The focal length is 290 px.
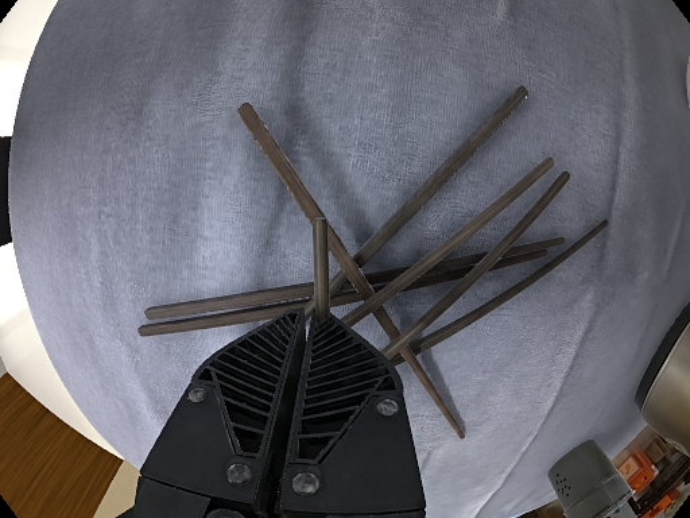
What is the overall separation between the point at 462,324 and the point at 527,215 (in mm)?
68

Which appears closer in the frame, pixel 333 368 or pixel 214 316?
pixel 333 368

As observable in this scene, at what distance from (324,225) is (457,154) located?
0.072 m

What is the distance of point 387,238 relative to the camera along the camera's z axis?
0.123 meters

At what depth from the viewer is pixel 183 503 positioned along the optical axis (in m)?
0.030

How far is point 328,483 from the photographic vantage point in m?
0.038

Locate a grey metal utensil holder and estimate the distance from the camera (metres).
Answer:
[582,470], 0.177 metres

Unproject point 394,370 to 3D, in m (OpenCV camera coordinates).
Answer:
(0.012, 0.028, 0.068)

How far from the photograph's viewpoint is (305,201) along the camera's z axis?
109mm

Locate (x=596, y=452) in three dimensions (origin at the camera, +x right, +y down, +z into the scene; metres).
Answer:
(0.290, 0.223, 0.185)

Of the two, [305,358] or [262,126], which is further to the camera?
[262,126]

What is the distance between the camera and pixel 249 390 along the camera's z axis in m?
0.061

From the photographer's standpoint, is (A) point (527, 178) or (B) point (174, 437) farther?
(A) point (527, 178)

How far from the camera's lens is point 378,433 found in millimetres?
49

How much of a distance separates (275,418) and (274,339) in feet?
0.102

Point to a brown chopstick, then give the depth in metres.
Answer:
(320, 224), 0.082 metres

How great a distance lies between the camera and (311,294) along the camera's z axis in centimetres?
13.6

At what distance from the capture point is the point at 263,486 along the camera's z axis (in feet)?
0.127
